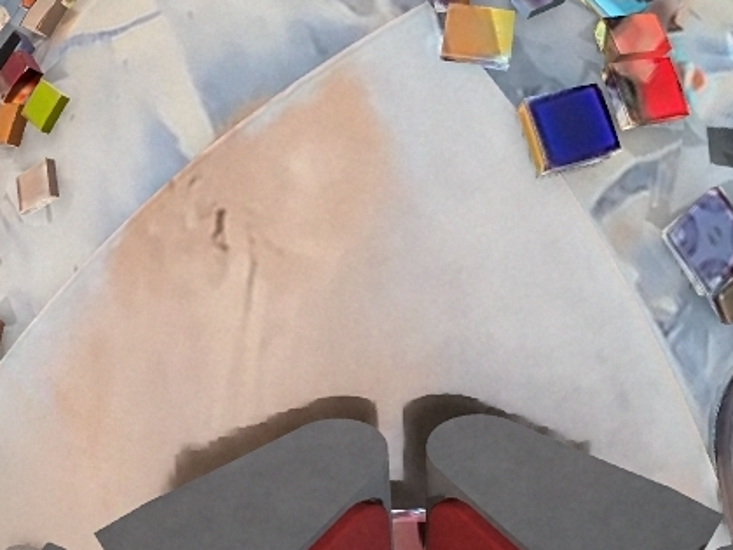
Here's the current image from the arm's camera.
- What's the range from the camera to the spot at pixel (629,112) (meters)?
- 0.105 meters.
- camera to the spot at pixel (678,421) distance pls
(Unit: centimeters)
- 10.9 centimeters.
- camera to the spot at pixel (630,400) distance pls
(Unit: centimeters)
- 11.0 centimeters.
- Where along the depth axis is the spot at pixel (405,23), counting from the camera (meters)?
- 0.115 meters.
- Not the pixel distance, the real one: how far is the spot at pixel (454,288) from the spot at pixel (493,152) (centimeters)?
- 3.7 centimeters.
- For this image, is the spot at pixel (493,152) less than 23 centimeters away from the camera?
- Yes.
